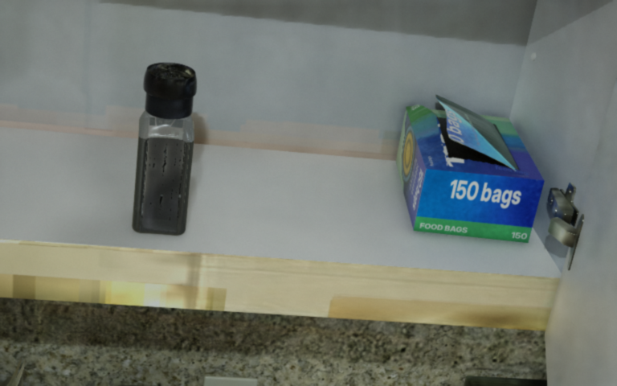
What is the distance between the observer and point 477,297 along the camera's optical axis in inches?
42.93

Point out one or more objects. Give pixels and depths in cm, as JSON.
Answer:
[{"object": "blue box", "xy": [463, 161], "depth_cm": 112.8}, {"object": "black pepper container", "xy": [158, 208], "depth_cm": 103.8}]

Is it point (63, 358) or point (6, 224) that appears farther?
point (63, 358)

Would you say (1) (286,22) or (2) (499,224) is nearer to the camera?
(2) (499,224)

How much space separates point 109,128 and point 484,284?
0.497m

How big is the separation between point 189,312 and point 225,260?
0.371 meters

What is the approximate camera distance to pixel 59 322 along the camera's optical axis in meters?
1.378

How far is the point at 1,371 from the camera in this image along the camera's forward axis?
140.3 centimetres

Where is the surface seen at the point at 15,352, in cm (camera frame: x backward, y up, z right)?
(-139.2, -21.7, -39.9)

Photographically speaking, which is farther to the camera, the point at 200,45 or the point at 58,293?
the point at 200,45

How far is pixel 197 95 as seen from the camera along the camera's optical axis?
4.100 ft

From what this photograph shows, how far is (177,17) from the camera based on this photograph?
1.204 m

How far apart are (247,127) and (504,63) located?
33.1 cm

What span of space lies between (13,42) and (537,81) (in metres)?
0.621

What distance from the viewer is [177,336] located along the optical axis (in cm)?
140.6

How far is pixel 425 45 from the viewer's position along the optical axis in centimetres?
125.0

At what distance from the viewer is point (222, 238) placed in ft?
3.502

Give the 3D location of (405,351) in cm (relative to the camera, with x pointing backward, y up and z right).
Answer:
(-145.6, -22.6, 13.8)
